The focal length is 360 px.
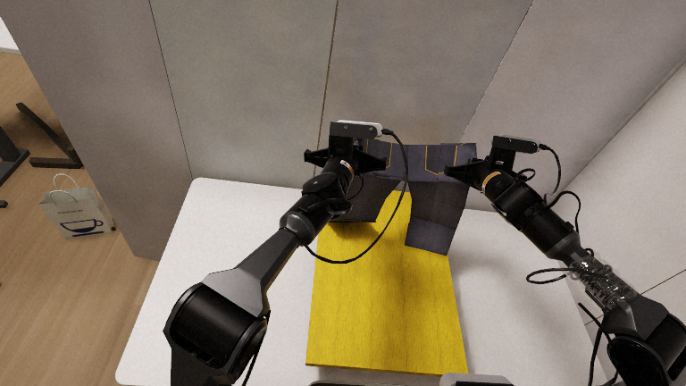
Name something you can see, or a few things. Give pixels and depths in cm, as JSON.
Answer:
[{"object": "paper bag", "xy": [71, 210], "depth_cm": 154.0}]

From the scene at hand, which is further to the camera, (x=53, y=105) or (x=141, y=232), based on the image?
(x=141, y=232)

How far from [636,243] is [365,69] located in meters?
0.847

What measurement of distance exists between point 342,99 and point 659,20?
0.720m

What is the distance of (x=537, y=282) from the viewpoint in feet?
1.872

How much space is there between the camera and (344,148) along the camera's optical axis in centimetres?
64.6

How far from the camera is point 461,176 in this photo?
2.397ft

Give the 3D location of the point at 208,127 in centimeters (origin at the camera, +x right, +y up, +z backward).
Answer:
(-37.7, 18.4, -100.4)

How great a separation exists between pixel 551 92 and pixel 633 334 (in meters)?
0.649

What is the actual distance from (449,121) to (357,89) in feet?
0.898

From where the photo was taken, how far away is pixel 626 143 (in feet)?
3.273

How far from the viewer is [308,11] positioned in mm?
750

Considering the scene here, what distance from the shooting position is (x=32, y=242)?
1635mm

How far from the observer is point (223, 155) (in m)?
1.083

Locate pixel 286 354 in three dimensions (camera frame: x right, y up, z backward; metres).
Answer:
(-0.133, -0.378, -0.840)

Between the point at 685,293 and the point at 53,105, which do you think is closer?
the point at 685,293

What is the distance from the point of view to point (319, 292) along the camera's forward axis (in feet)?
2.816

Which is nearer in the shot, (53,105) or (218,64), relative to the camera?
(218,64)
